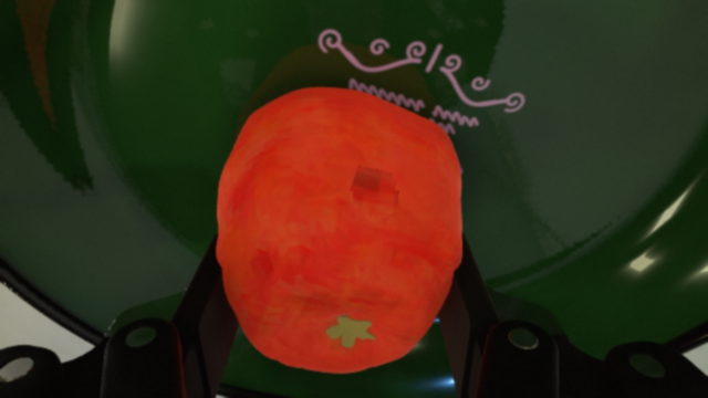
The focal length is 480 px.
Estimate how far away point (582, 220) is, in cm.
15.2
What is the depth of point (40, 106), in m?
0.114
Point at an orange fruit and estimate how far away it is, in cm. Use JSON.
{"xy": [295, 262], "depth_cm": 9.2}
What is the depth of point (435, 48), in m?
0.113
